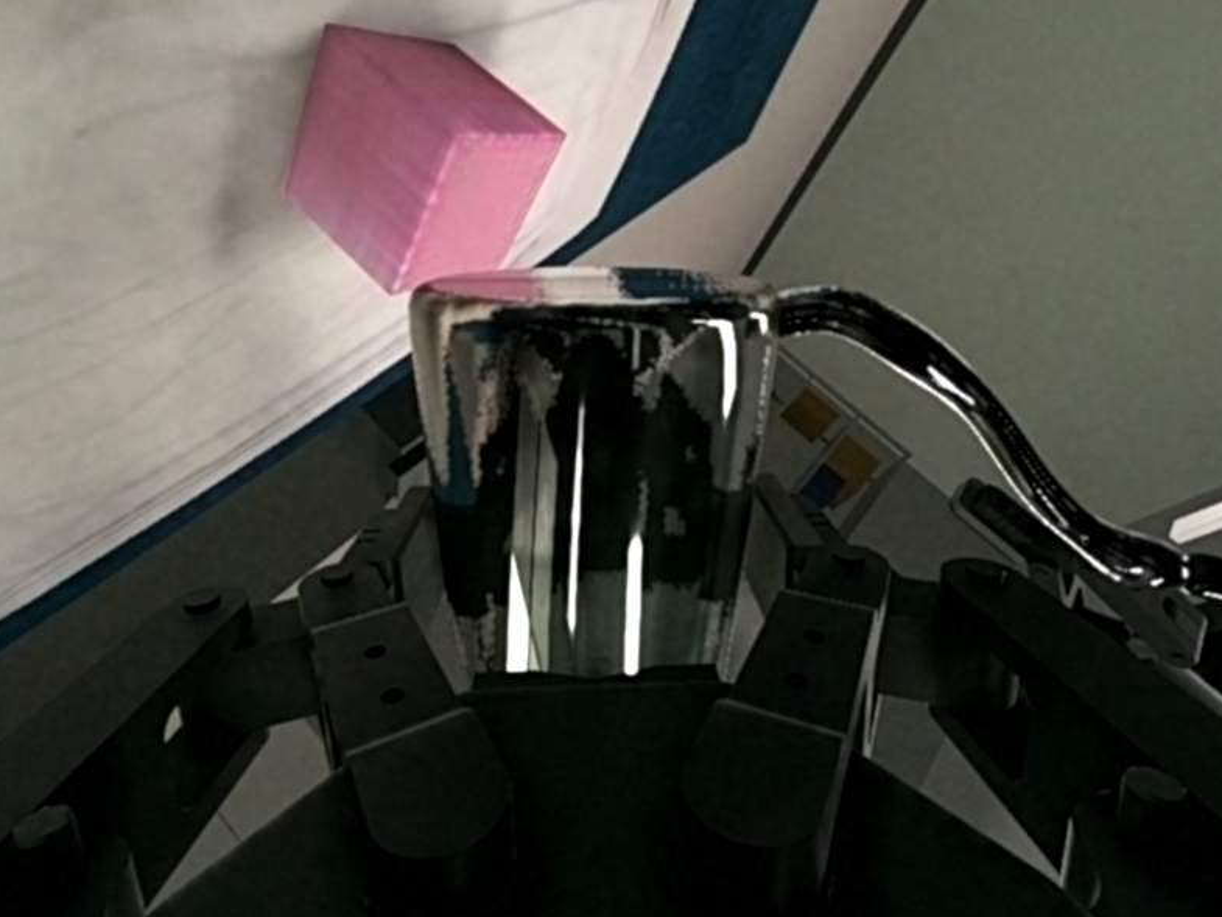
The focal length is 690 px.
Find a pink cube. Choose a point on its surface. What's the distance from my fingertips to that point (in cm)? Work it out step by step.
Where the fingertips would meet: pixel (593, 523), depth ≈ 15.4 cm
Pink cube: pixel (447, 198), depth ≈ 24.8 cm
Forward = object depth − fingertip depth = 24.8 − 15.4 = 9.4 cm
Right of the fingertips ≈ -5.2 cm
Down from the fingertips ≈ -9.7 cm
Total distance = √(forward² + right² + down²) = √(9.4² + (-5.2)² + (-9.7)²) = 14.5 cm
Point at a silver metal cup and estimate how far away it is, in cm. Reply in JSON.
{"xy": [606, 497], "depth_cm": 10.7}
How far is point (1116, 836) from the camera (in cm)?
6.8
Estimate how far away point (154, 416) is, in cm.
31.8
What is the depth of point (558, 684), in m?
0.086
